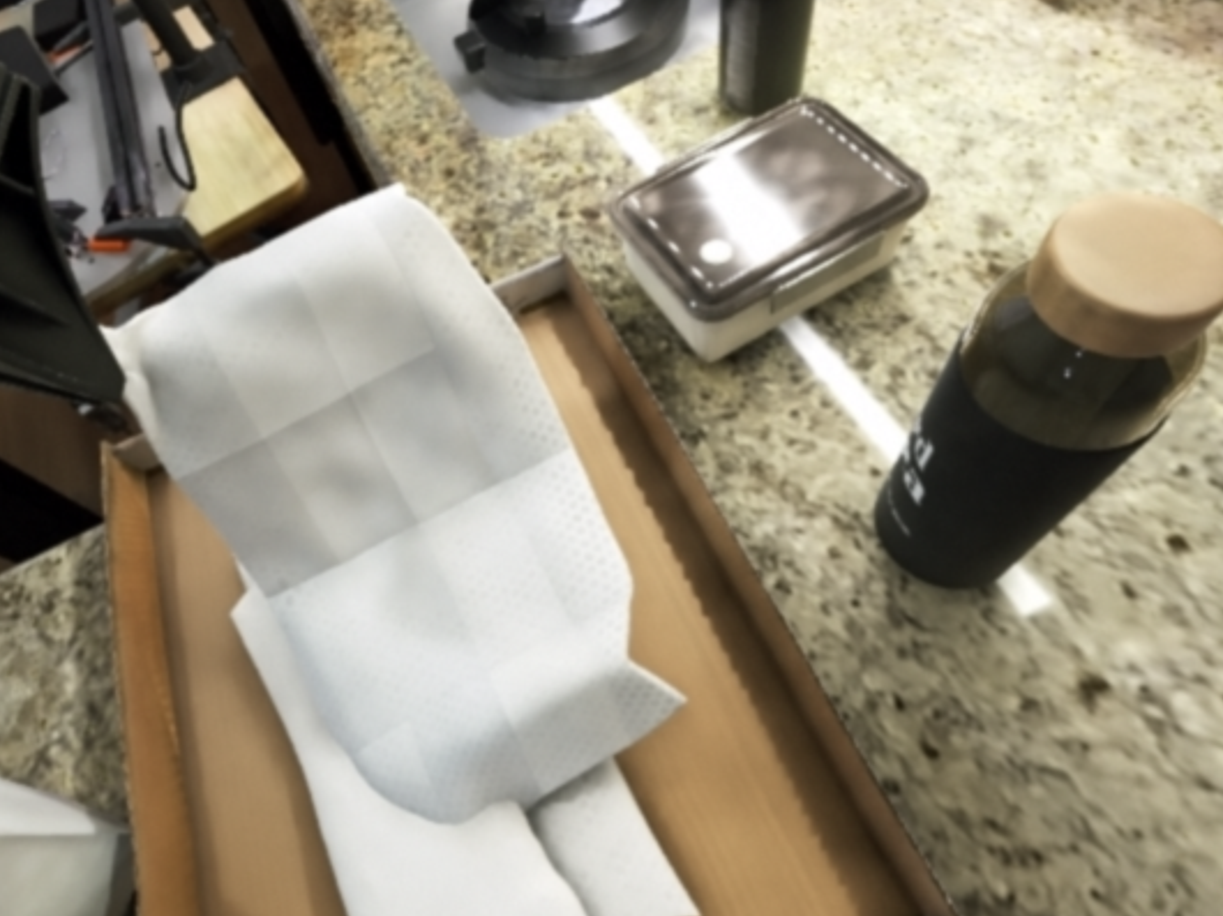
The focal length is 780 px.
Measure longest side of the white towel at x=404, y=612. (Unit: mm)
282 millimetres

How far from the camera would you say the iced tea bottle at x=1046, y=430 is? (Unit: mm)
264 millimetres

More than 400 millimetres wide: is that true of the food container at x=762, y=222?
no

